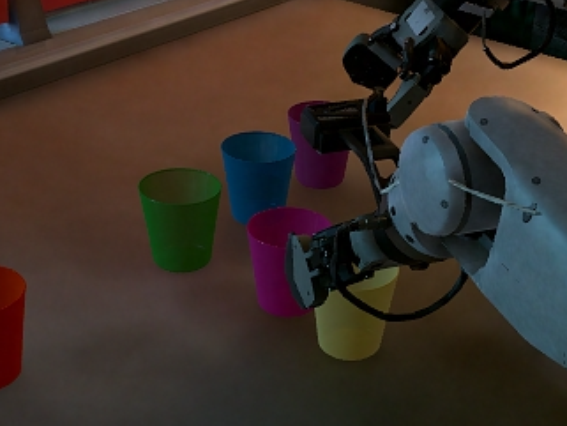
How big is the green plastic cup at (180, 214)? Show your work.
Physical size ≈ 10.6 cm
Edge pixels: (180, 168), (180, 271)
Size in the image = 271 − 168 = 103 px
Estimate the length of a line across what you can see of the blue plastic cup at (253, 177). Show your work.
Physical size ≈ 6.8 cm
Edge pixels: (227, 182), (291, 171)
Size in the image = √((291 − 227)² + (182 − 171)²) = 65 px
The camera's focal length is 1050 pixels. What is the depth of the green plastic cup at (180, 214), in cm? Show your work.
Depth = focal length × physical size / size in the image = 1050 × 10.6 / 103 = 108.1 cm
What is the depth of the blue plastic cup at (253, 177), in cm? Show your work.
Depth = focal length × physical size / size in the image = 1050 × 6.8 / 65 = 109.8 cm
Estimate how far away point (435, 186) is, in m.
0.664
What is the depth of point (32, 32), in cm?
139.1
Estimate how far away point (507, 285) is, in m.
0.647
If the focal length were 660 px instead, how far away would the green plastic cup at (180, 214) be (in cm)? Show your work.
Depth = focal length × physical size / size in the image = 660 × 10.6 / 103 = 67.9 cm
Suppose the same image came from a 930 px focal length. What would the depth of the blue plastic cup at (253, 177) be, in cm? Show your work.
Depth = focal length × physical size / size in the image = 930 × 6.8 / 65 = 97.3 cm
